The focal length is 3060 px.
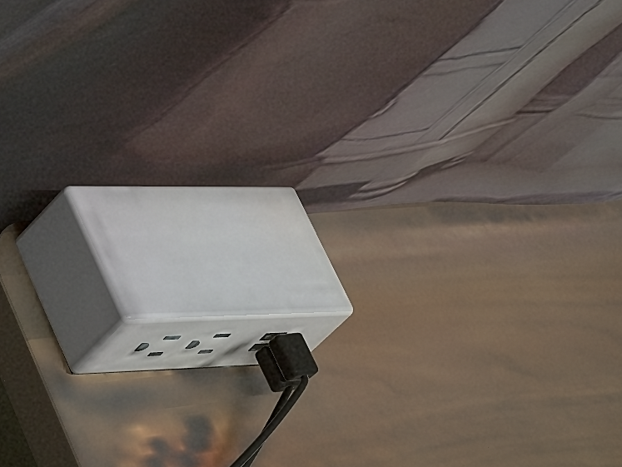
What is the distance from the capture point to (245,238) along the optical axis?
1.37 meters

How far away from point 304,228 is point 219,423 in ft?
0.34

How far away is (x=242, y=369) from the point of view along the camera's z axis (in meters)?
1.39

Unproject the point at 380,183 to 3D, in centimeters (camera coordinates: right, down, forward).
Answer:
(3.4, -2.4, 148.8)

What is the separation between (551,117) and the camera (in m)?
1.50

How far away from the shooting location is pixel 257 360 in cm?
137.1

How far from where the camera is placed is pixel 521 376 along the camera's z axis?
59.86 inches

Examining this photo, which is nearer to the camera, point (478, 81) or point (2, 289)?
point (2, 289)

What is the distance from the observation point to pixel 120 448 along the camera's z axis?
131.0 centimetres

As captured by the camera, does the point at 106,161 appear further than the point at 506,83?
No

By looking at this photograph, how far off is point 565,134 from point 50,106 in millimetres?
352

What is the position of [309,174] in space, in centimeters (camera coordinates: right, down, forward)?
(-0.1, -2.8, 142.5)

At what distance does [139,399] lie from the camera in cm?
133.5

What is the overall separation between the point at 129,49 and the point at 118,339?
133 mm

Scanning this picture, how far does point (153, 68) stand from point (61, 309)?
120 mm

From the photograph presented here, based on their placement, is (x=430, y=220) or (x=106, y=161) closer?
(x=106, y=161)

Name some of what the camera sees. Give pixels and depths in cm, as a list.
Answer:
- white power outlet box (93, 274): 130.2 cm

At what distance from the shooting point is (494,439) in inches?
58.22
